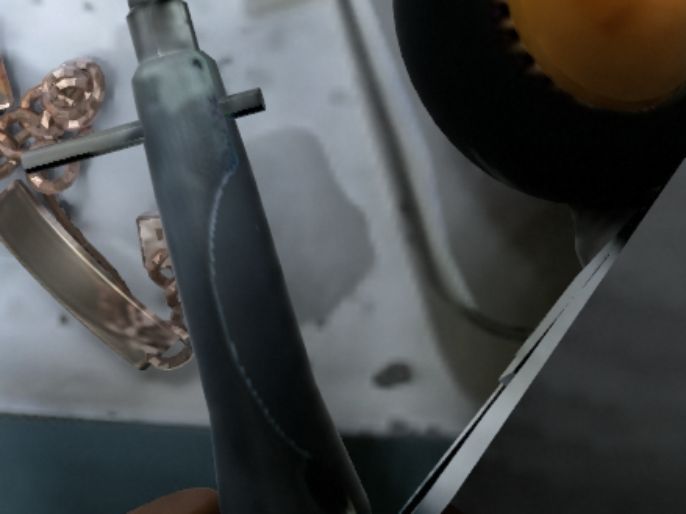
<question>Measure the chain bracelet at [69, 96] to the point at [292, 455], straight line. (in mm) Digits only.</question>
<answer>90</answer>
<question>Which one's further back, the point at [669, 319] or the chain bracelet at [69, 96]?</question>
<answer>chain bracelet at [69, 96]</answer>
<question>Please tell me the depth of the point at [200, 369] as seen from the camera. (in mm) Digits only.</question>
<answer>185</answer>
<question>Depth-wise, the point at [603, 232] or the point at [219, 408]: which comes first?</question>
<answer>point at [219, 408]</answer>
